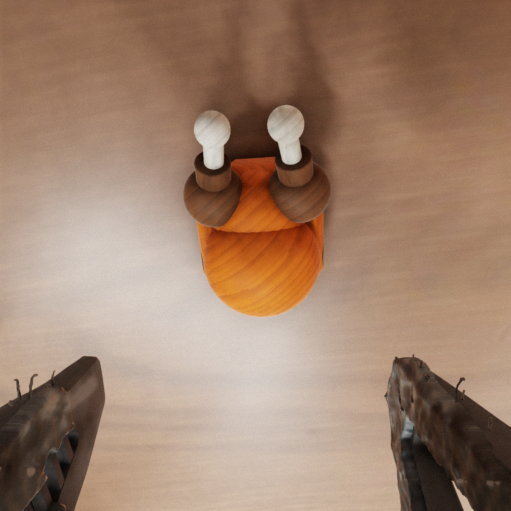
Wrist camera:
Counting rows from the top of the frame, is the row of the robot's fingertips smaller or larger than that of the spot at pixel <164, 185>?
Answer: larger
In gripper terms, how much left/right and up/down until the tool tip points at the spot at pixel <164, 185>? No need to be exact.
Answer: left 4 centimeters and up 3 centimeters
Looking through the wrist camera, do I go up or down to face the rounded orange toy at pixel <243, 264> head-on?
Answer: up
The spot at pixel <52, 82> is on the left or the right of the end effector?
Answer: left
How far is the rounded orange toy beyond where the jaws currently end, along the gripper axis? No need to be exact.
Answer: 4 centimeters
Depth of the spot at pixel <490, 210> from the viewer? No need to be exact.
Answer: 16 centimeters
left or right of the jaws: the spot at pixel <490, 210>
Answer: right
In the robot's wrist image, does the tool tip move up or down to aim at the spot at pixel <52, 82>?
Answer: up
